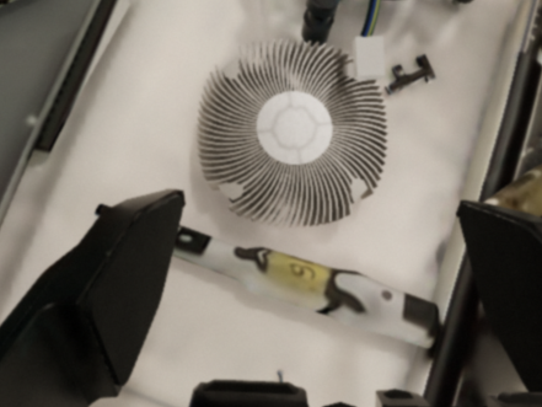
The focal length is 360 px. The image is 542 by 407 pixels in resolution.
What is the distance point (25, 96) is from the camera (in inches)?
5.48

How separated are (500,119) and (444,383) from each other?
0.401 feet

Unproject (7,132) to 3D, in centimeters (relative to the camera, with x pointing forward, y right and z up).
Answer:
(13.8, -9.4, 2.6)

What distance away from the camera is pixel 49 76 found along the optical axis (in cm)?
14.0

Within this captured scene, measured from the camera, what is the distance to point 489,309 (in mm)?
87

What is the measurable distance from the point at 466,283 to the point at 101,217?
14.7 centimetres

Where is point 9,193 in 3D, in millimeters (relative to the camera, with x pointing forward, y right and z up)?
(136, -92, 3)

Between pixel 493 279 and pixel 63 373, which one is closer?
pixel 63 373

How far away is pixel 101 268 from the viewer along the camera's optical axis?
0.066 meters

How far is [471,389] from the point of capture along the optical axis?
0.490 feet

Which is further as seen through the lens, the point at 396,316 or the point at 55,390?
the point at 396,316

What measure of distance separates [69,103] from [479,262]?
18.0 centimetres

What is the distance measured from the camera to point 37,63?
14.1cm

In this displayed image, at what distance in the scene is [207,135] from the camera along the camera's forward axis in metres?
0.158

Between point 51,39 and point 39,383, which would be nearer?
point 39,383

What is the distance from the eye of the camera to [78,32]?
5.59 inches

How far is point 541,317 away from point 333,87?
0.121 m
